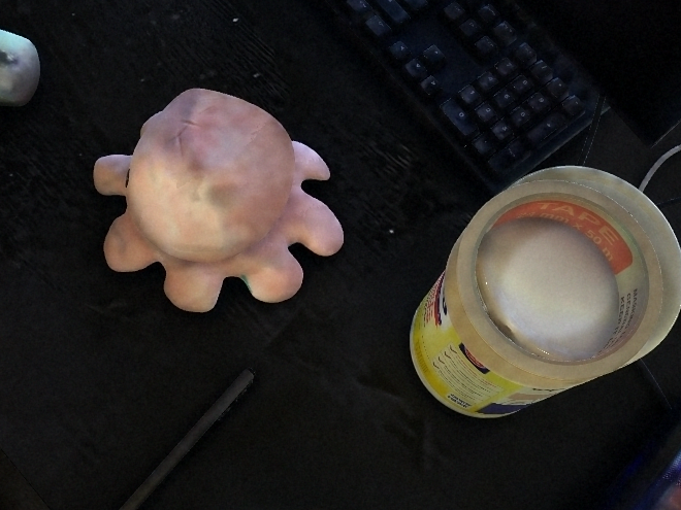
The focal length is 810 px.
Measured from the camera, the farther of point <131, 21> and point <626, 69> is point <131, 21>.
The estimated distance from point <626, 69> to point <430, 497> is 32.2 cm.
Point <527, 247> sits 40.6 cm from the camera.
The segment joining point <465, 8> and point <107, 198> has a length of 32.0 cm.
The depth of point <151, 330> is 58.4 cm.
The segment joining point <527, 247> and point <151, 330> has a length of 29.7 cm.
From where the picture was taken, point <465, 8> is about 65.3 cm away.
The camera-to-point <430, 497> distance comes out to 56.6 cm.
